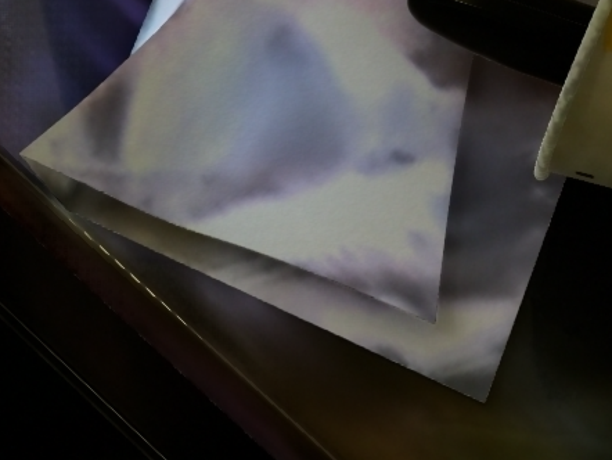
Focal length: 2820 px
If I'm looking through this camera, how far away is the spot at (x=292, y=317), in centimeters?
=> 58.3
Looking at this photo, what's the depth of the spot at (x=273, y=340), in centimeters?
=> 58.1
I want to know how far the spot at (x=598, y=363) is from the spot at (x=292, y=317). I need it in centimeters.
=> 6.4
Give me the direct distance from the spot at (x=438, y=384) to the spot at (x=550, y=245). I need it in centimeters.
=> 4.0
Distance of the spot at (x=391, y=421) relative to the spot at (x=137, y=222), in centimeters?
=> 7.2
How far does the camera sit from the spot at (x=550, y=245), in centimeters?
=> 58.9
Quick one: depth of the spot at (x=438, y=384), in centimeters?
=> 57.3
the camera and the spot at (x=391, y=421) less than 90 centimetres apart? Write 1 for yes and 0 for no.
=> 1
